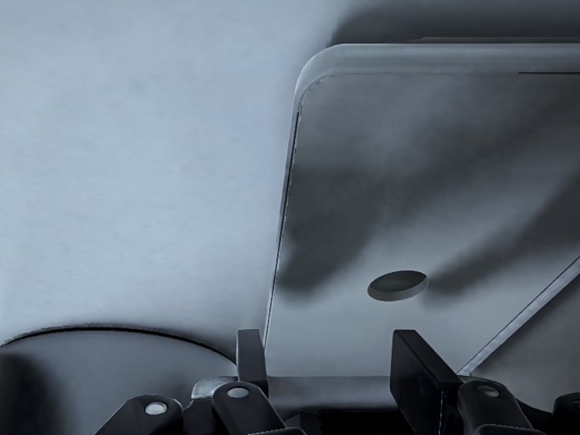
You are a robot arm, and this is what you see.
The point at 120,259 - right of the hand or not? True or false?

False.

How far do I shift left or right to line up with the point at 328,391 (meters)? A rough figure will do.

Right by 0.04 m.

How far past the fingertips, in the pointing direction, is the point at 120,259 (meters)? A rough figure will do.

0.04 m.

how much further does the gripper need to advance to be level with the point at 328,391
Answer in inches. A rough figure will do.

6 in.

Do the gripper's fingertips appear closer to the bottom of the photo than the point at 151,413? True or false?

False.

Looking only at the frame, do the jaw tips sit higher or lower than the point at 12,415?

Higher.

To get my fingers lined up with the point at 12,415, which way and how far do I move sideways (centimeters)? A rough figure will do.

Left by 13 cm.

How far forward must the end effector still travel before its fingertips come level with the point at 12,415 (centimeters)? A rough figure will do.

6 cm.

